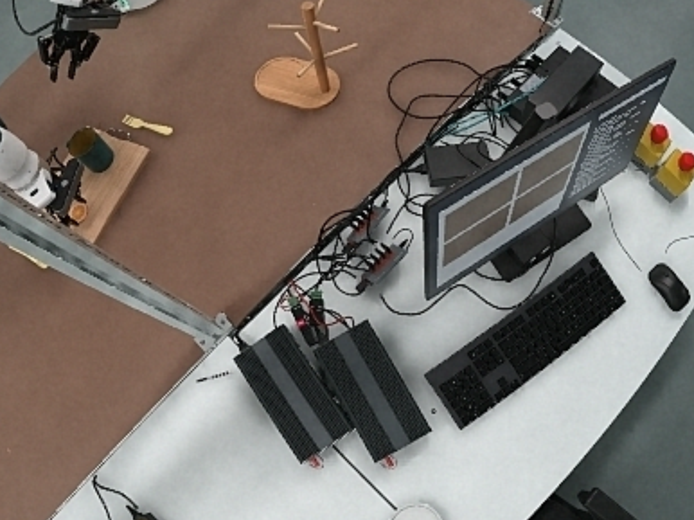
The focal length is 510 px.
Prompt: Which is the far one, the power supply at (284, 369) or the wooden mug tree at (306, 78)?
Response: The wooden mug tree

Prompt: Which is closest to the camera between the keyboard at (563, 304) and the monitor at (511, 191)?
Response: The monitor

Prompt: Order the spot at pixel (166, 508) and the spot at pixel (522, 90) by distance to the camera: which is closest?
Response: The spot at pixel (166, 508)

Prompt: the camera and the black cables at (344, 256) more than 300 cm apart?
Response: No

Prompt: Which is farther away in this picture, the spot at pixel (513, 8) or the spot at pixel (507, 479)?
Response: The spot at pixel (513, 8)

Prompt: Is the spot at pixel (106, 83) more in the foreground than the spot at pixel (263, 375)?
Response: No

